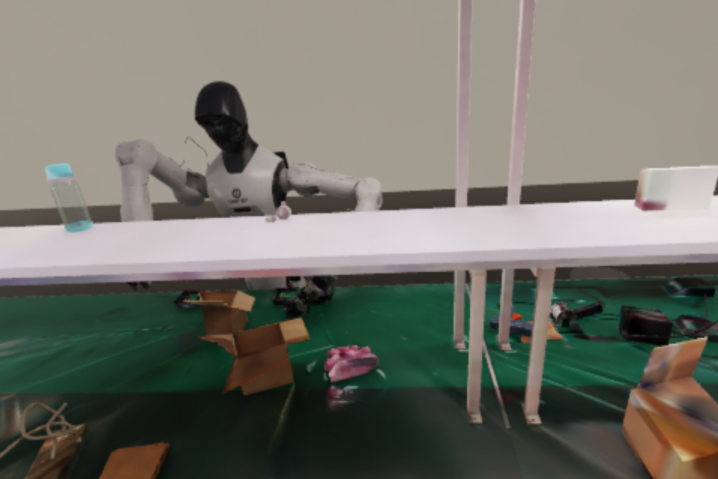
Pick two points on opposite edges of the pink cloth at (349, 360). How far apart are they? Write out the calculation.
Actual size ≈ 15.8 cm
Endpoints: (324, 367), (374, 354)
Size in pixels = √((374 - 324)² + (367 - 354)²) = 52 px
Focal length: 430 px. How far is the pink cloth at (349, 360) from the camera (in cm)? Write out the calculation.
Distance = focal length · actual size / size in pixels = 430 · 15.8 / 52 = 130.7 cm
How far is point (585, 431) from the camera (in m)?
1.07
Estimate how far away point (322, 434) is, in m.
1.12
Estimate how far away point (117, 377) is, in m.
1.39
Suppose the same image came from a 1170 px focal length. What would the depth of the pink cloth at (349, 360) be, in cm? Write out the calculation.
Distance = focal length · actual size / size in pixels = 1170 · 15.8 / 52 = 355.5 cm
